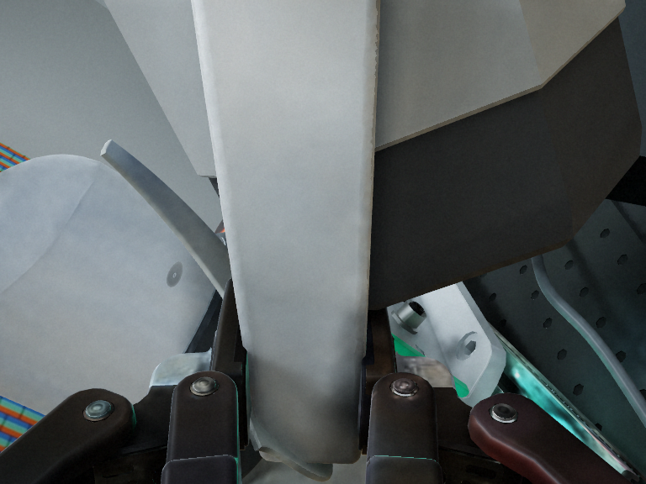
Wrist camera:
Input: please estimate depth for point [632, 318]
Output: approximately 34.4 centimeters
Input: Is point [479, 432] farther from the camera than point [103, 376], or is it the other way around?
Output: point [103, 376]
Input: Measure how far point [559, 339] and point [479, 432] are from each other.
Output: approximately 26.4 centimeters
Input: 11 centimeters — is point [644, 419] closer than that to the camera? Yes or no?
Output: no
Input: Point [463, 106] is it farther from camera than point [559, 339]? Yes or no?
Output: no
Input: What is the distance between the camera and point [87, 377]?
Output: approximately 29.5 centimeters
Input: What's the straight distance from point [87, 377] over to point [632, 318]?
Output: approximately 24.5 centimeters
